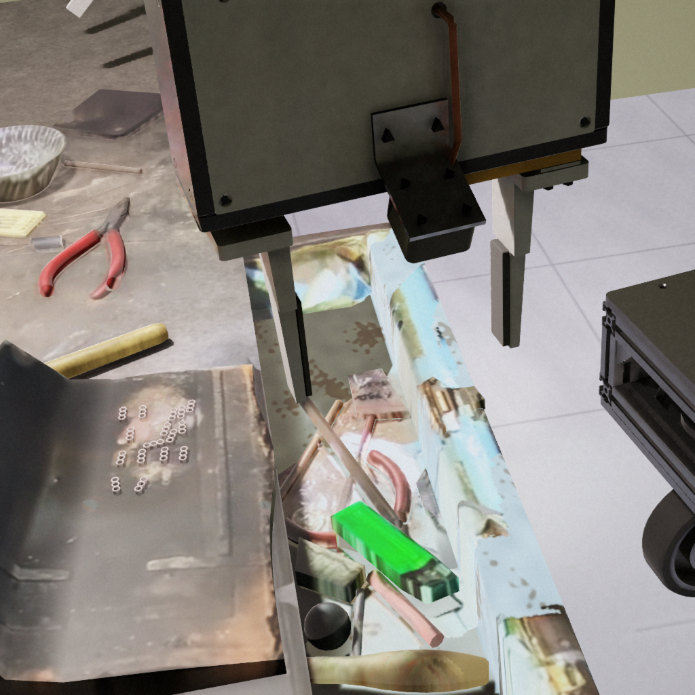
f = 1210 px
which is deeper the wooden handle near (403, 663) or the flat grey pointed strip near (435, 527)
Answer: the flat grey pointed strip
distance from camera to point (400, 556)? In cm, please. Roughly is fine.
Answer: 63 centimeters
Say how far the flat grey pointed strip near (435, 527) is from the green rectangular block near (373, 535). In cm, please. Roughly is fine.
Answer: 4 centimeters
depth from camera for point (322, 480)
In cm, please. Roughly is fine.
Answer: 72 centimeters
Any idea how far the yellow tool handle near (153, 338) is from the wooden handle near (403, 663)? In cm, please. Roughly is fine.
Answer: 24 centimeters
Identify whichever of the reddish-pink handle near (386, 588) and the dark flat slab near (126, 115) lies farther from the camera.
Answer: the dark flat slab
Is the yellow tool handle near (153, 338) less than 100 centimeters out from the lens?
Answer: yes
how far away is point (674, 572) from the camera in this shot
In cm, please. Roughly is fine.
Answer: 132 centimeters
